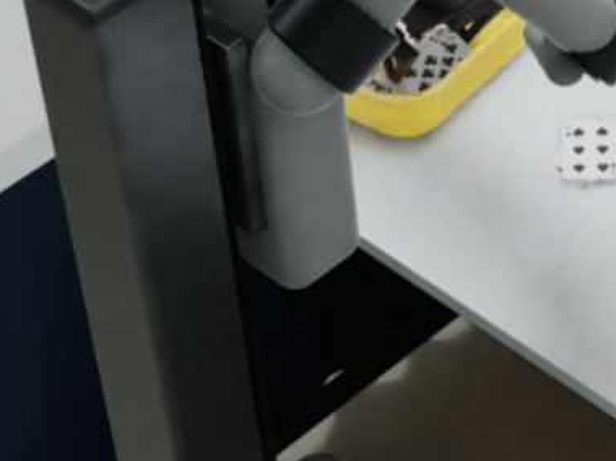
**Question:** What distance is the point at (486,305) from the camera at? Roughly is fine.
**Answer:** 9 ft

**Question:** Looking at this photo, what's the depth of the point at (399,257)? Roughly is fine.
**Answer:** 9 ft

**Question:** How far into the scene is the point at (103,280), counting from the camera? Roughly is fine.
**Answer:** 8 ft

**Question:** What's the distance to the point at (280,262) from the camera position? Roughly is fine.
**Answer:** 9 ft

